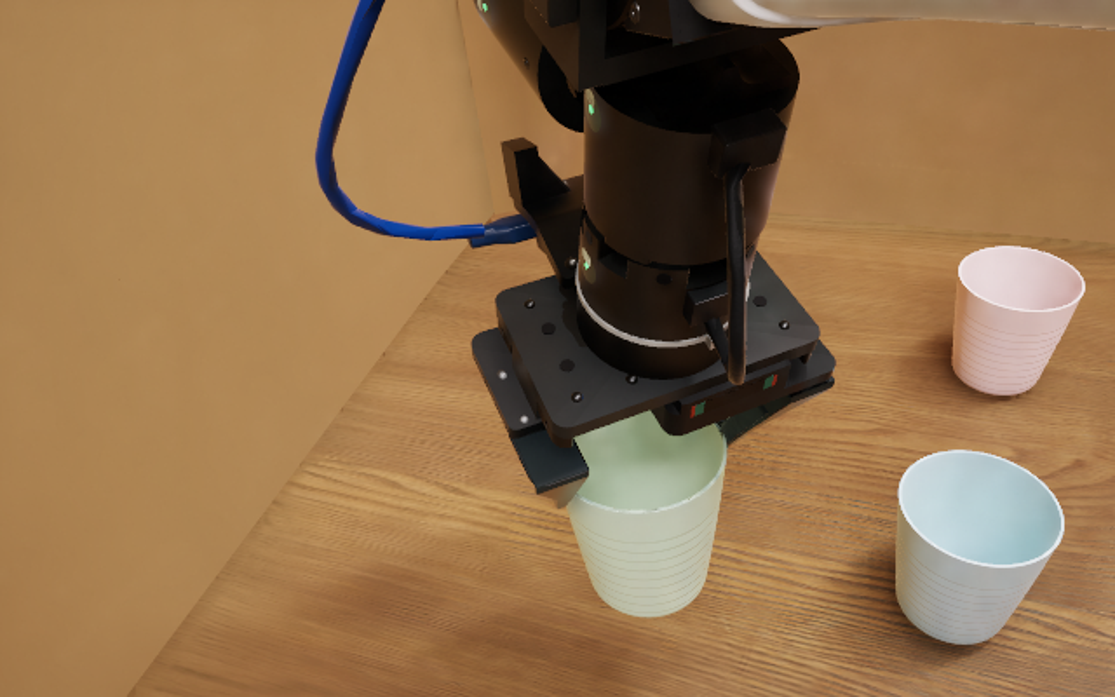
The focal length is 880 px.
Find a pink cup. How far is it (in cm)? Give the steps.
Position in the image: (1025, 291)
Opposite edges: (968, 385), (1036, 249)
Apparent span = √((1036 − 968)² + (385 − 249)²) = 152 px
Physical span ≈ 10.3 cm
Depth = focal length × physical span / apparent span = 880 × 10.3 / 152 = 59.6 cm
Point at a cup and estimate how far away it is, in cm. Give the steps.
Position in the image: (981, 541)
Opposite edges: (908, 618), (1012, 463)
Apparent span = √((1012 − 908)² + (618 − 463)²) = 187 px
Physical span ≈ 9.9 cm
Depth = focal length × physical span / apparent span = 880 × 9.9 / 187 = 46.6 cm
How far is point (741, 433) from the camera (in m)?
0.370
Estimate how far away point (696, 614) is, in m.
0.503
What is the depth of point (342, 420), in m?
0.661
